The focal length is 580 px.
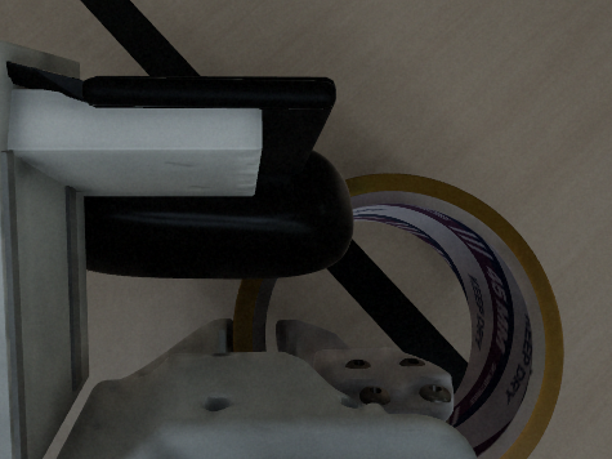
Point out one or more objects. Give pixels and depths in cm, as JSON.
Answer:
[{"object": "large yellow tape roll", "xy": [508, 406], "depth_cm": 18.0}]

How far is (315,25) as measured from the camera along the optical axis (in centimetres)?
26.8

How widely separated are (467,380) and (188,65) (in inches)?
6.86

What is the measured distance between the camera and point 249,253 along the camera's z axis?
4.60 inches

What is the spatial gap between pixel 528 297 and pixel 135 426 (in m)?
0.126

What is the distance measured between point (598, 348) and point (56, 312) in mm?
248

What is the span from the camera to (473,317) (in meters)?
0.218

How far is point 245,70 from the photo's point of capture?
0.262 metres

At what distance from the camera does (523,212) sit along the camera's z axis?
0.274 m

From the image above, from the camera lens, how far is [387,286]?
0.861ft

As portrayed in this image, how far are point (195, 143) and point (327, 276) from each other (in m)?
0.191

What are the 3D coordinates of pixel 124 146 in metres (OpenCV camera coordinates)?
(-0.024, -0.011, 0.071)

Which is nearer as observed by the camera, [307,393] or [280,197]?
[307,393]

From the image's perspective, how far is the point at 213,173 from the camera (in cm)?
8.7

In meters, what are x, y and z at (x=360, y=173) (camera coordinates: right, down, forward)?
(0.023, -0.026, 0.265)

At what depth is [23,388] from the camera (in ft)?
0.251
